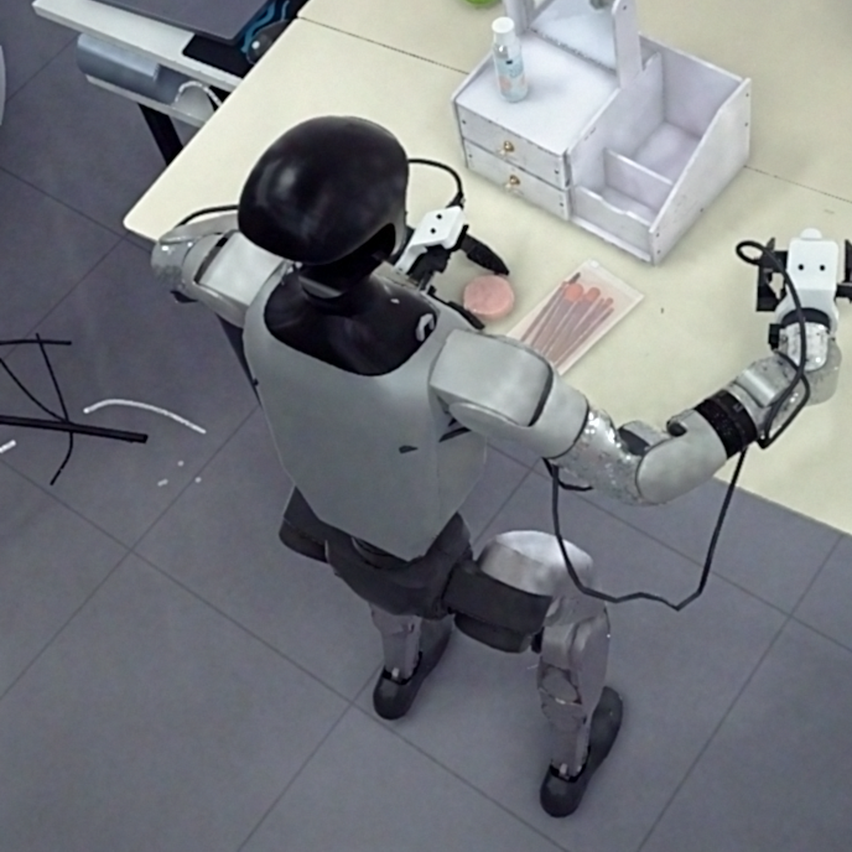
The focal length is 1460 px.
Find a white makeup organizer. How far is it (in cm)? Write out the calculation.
Location: (643, 133)
Edge pixels: (537, 205), (636, 8)
Size in pixels = sqrt((636 - 537)**2 + (205 - 8)**2) = 220 px
Actual size ~ 25.6 cm
Distance = focal length * actual size / size in pixels = 1460 * 25.6 / 220 = 169.9 cm
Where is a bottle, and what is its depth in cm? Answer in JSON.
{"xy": [508, 77], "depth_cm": 161.0}
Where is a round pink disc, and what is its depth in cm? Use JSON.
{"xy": [488, 300], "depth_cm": 162.5}
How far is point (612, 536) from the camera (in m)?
2.332
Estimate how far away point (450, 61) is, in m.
1.857
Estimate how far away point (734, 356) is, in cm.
156.2
